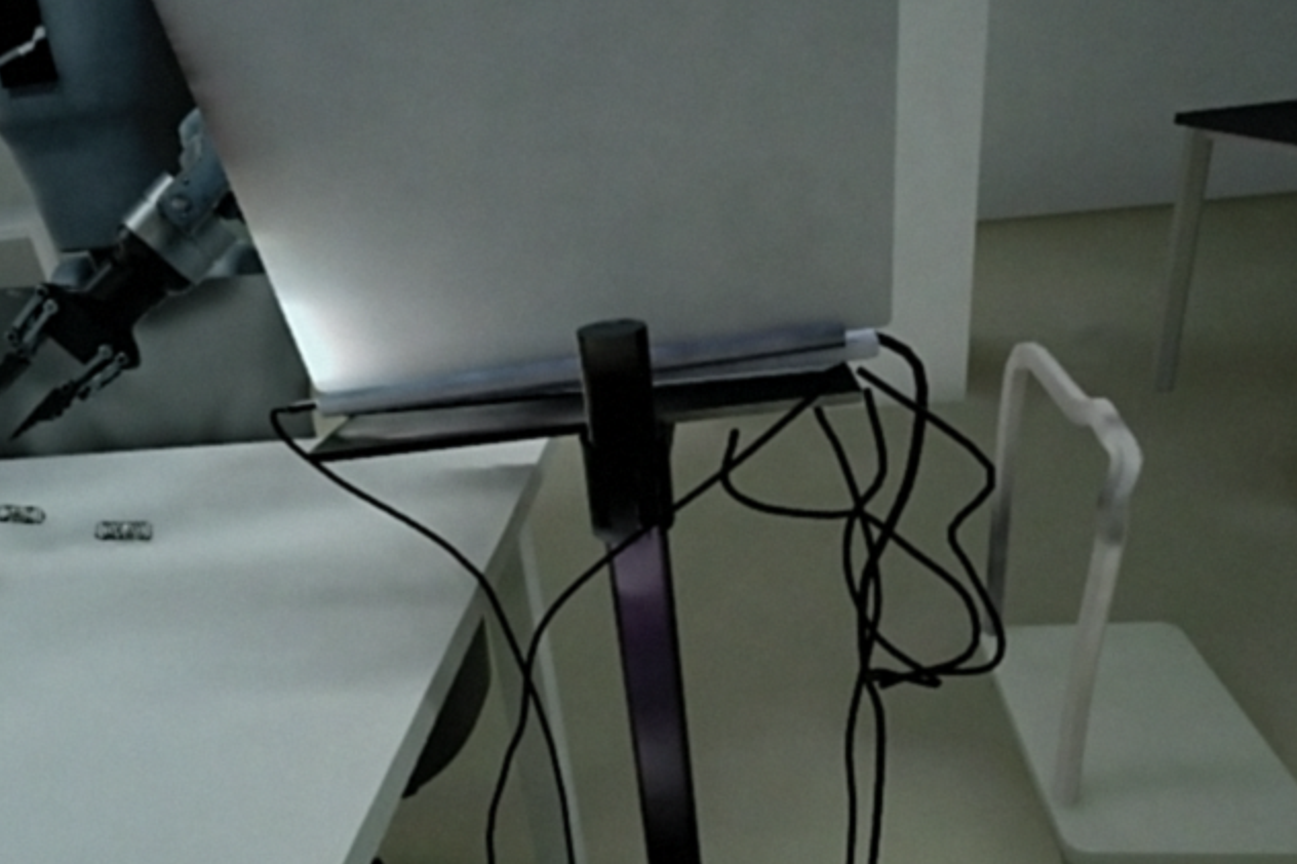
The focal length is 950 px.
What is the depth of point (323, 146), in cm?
51.5
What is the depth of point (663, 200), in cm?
52.0
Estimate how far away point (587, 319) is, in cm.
56.9
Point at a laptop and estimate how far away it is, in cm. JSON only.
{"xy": [573, 101], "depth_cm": 49.0}
